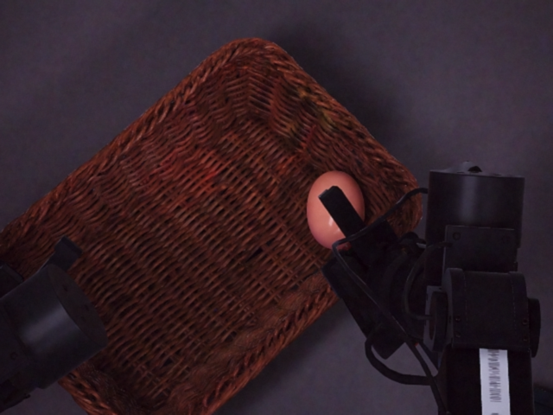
Q: How far does the brown wicker basket @ (92,227) sit from the spot at (510,401)? Round it. Tell me briefly.
A: 0.4 m
Q: What is the depth value of the brown wicker basket @ (92,227)? Round it. Tell me briefly.
A: About 1.6 m from the camera.
Q: Kindly provide the distance between the spot at (120,41) and the spot at (482,347). Round it. Tell me briefly.
A: 0.5 m or so.
Q: What distance separates the spot at (292,366) from the spot at (59,201)? Round it. Tell me briefly.
A: Looks like 0.2 m.
Q: does the camera sit more than 2 m from the spot at (482,347)
Reply YES or NO.
A: NO.
